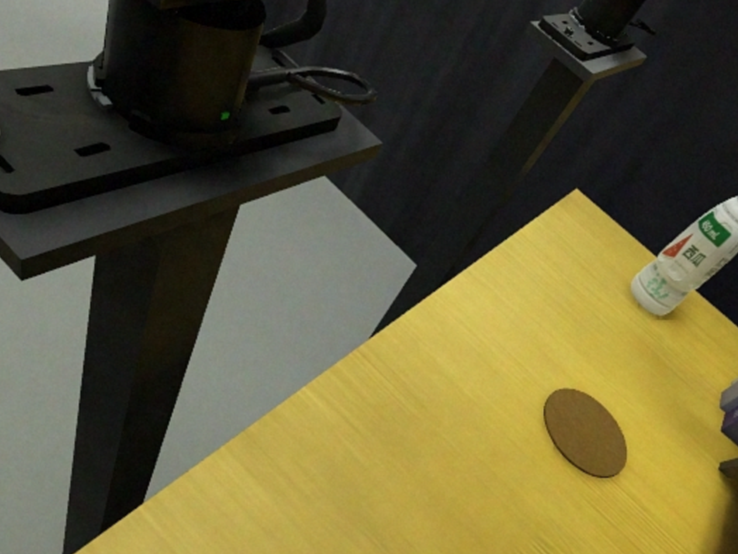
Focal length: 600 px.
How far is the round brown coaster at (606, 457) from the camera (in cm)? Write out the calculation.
Actual span ≈ 9.9 cm
Opposite edges: (548, 396), (622, 469)
Span in the image = sqrt((622 - 548)^2 + (469 - 396)^2) = 104 px
Depth = focal length * actual span / span in the image = 600 * 9.9 / 104 = 57.1 cm
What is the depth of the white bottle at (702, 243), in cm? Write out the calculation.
Actual span ≈ 6.3 cm
Opposite edges: (688, 227), (722, 266)
Span in the image = sqrt((722 - 688)^2 + (266 - 227)^2) = 52 px
Depth = focal length * actual span / span in the image = 600 * 6.3 / 52 = 72.7 cm
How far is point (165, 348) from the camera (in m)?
0.411
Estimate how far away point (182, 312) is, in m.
0.391
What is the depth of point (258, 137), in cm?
30.8
